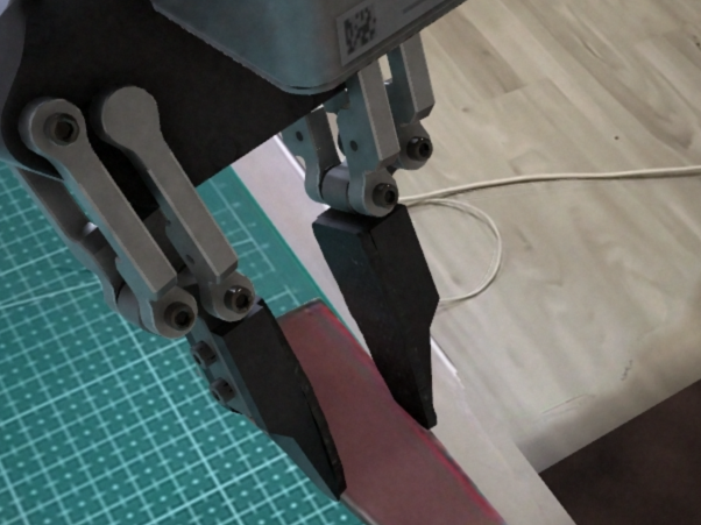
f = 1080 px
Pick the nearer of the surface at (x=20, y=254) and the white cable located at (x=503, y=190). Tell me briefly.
Going with the surface at (x=20, y=254).
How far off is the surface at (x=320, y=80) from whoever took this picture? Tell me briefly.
Around 149 mm.
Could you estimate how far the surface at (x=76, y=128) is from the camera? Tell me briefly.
Depth: 178 mm.
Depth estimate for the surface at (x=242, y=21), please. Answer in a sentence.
Its depth is about 149 mm.
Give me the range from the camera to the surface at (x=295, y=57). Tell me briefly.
Roughly 146 mm.
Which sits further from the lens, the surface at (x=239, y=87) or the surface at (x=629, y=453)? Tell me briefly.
Farther: the surface at (x=629, y=453)
